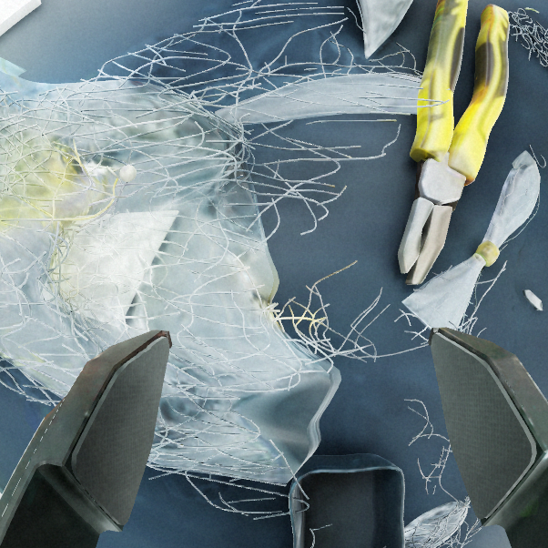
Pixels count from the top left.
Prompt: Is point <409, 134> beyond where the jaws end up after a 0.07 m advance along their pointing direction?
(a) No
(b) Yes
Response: b

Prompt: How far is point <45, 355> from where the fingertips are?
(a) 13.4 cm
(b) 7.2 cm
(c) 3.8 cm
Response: a

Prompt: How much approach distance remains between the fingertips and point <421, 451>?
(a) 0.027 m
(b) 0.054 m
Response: a

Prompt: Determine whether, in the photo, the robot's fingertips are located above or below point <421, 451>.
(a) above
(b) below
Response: a

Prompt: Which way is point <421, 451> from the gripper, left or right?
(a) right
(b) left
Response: a

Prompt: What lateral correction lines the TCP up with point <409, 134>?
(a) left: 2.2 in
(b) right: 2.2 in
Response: b

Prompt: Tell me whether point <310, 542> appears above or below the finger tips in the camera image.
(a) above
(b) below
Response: b

